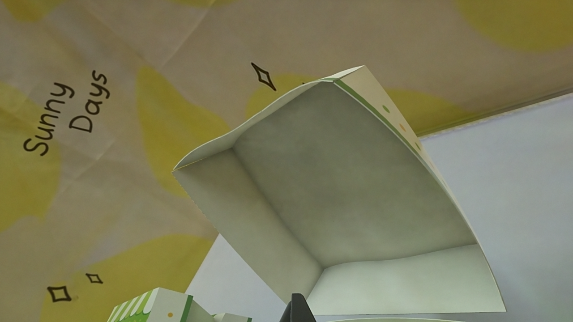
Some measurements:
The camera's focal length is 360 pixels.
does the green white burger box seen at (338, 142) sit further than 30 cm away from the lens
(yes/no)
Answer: no
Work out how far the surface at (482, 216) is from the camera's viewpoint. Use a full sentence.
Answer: The distance between the lens and the surface at (482, 216) is 29.9 cm.
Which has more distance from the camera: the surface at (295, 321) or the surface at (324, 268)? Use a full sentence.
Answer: Given the surface at (324, 268) and the surface at (295, 321), the farther one from the lens is the surface at (324, 268).
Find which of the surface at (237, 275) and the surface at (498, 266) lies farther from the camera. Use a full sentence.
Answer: Checking the surface at (237, 275) against the surface at (498, 266), the farther from the camera turns out to be the surface at (237, 275).
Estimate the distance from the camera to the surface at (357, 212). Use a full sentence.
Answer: The surface at (357, 212) appears at a camera distance of 19.7 cm.
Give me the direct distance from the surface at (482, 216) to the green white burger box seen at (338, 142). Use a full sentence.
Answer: distance from the surface at (482, 216) to the green white burger box seen at (338, 142) is roughly 19.3 cm
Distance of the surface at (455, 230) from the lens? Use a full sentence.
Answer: Seen from the camera, the surface at (455, 230) lies at a depth of 17.0 cm.
